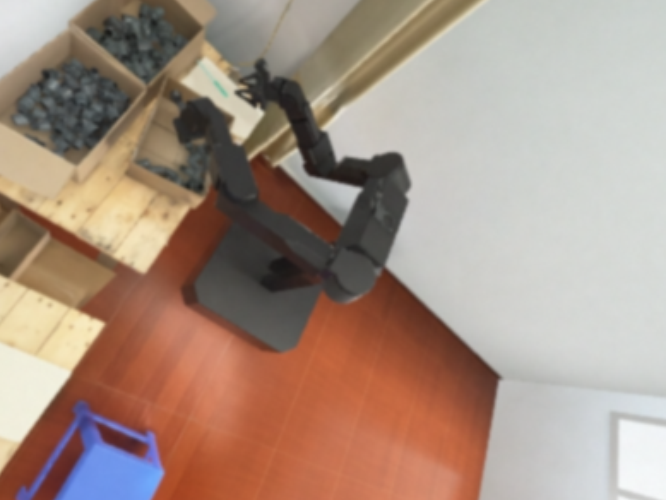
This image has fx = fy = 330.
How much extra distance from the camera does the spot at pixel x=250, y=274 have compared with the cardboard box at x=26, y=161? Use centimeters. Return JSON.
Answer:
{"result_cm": 79.3}
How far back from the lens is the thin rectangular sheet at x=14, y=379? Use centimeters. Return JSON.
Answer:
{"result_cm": 72.9}
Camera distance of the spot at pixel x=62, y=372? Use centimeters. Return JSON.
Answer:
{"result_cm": 78.8}
